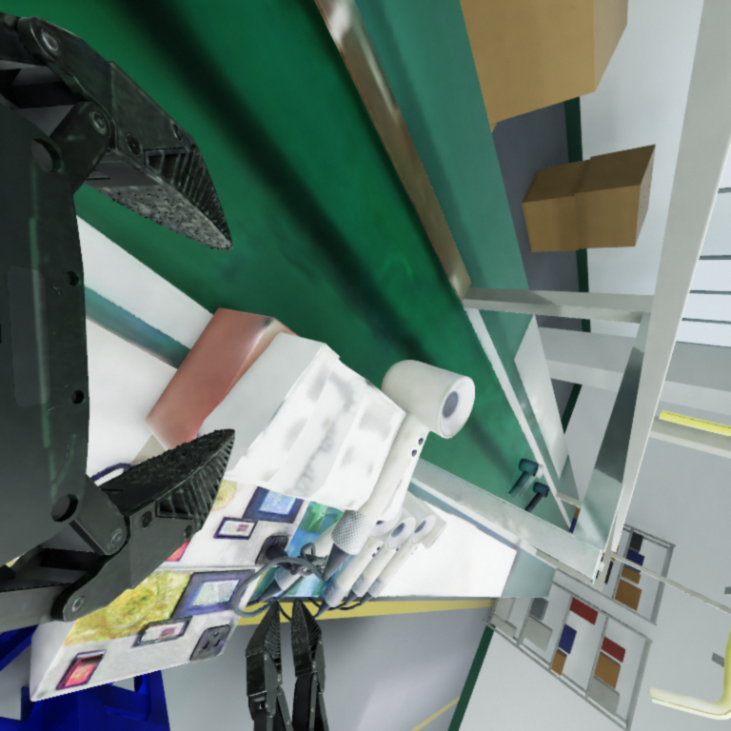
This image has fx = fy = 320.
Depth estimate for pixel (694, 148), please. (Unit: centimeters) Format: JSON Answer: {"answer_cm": 12.3}
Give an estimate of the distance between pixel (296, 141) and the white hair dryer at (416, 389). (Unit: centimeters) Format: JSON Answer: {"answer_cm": 37.6}
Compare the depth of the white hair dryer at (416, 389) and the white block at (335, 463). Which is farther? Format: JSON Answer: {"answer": "white hair dryer"}
